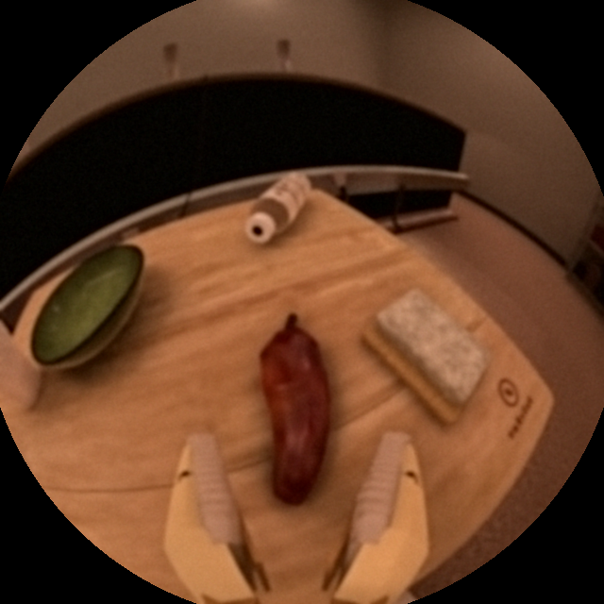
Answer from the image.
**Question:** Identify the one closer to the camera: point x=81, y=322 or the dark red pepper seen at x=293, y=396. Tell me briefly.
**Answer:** The dark red pepper seen at x=293, y=396 sits closer.

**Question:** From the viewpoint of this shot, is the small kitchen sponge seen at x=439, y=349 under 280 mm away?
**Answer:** yes

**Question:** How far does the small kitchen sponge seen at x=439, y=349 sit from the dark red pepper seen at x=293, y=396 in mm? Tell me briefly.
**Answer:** Somewhere around 120 mm.

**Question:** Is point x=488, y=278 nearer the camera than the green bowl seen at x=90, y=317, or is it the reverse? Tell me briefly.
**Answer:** the green bowl seen at x=90, y=317

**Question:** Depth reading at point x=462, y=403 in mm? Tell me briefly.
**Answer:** The camera is 130 mm from point x=462, y=403.

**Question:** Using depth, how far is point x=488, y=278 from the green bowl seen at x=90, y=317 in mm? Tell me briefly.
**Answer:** My estimate is 1613 mm.

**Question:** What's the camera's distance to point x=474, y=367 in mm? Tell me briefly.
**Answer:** 136 mm.

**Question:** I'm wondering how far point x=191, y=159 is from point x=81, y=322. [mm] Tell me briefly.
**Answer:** Best guess: 666 mm.

